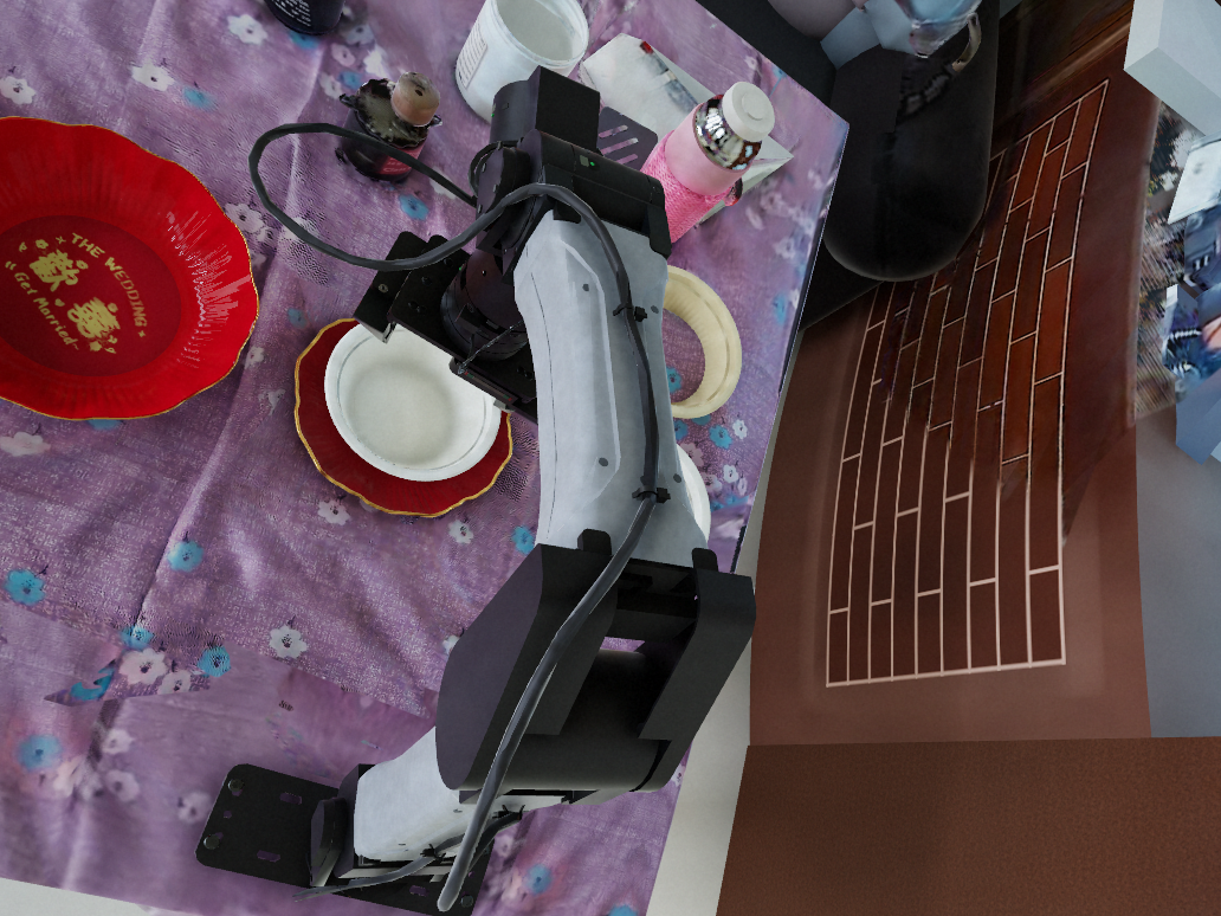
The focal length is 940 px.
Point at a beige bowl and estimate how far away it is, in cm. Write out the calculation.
Position in the image: (704, 307)
Edges: (698, 277), (709, 413)
Apparent size = √((709 - 698)² + (413 - 277)²) = 136 px
Real size ≈ 13.9 cm
Depth = focal length · real size / apparent size = 940 · 13.9 / 136 = 96.1 cm
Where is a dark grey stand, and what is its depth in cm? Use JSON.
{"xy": [645, 137], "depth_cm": 82.7}
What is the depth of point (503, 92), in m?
0.529
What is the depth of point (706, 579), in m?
0.366
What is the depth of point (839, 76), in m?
1.639
